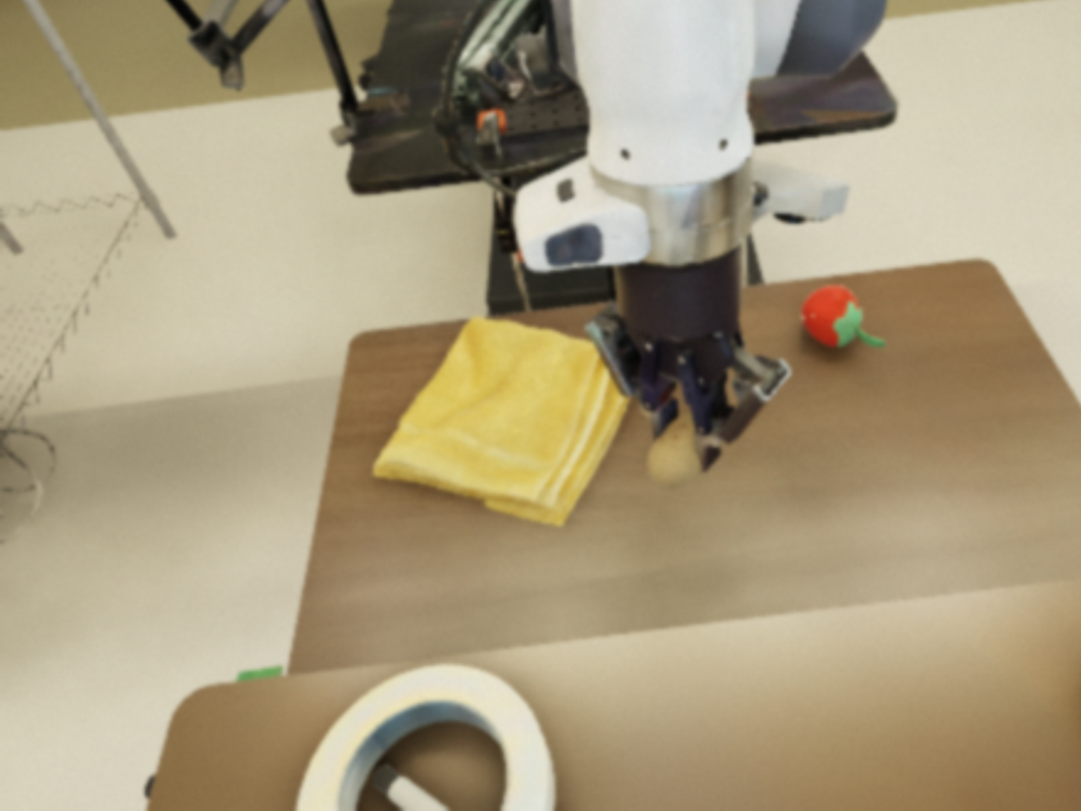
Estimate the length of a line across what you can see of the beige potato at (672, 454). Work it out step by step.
Real span ≈ 4.0 cm
Endpoints: (667, 428), (679, 486)
Apparent span = √((679 - 667)² + (486 - 428)²) = 59 px
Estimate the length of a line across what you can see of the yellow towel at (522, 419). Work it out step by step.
Real span ≈ 17.4 cm
Endpoints: (421, 390), (608, 444)
Apparent span = √((608 - 421)² + (444 - 390)²) = 195 px
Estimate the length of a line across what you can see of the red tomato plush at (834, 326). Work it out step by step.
Real span ≈ 4.6 cm
Endpoints: (816, 338), (861, 310)
Apparent span = √((861 - 816)² + (338 - 310)²) = 53 px
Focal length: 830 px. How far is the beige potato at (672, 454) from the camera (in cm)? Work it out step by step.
Depth = focal length · real span / apparent span = 830 · 4.0 / 59 = 56.3 cm
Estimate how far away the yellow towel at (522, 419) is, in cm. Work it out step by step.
Depth = focal length · real span / apparent span = 830 · 17.4 / 195 = 74.1 cm
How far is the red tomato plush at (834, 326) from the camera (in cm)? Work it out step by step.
Depth = focal length · real span / apparent span = 830 · 4.6 / 53 = 72.0 cm
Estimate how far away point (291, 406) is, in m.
1.705
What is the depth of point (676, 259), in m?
0.432
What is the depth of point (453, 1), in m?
1.182
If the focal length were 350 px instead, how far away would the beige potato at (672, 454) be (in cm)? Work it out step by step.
Depth = focal length · real span / apparent span = 350 · 4.0 / 59 = 23.7 cm
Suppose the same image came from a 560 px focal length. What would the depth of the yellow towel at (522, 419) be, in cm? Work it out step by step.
Depth = focal length · real span / apparent span = 560 · 17.4 / 195 = 50.0 cm
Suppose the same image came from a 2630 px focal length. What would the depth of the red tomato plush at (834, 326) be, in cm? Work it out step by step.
Depth = focal length · real span / apparent span = 2630 · 4.6 / 53 = 228.3 cm
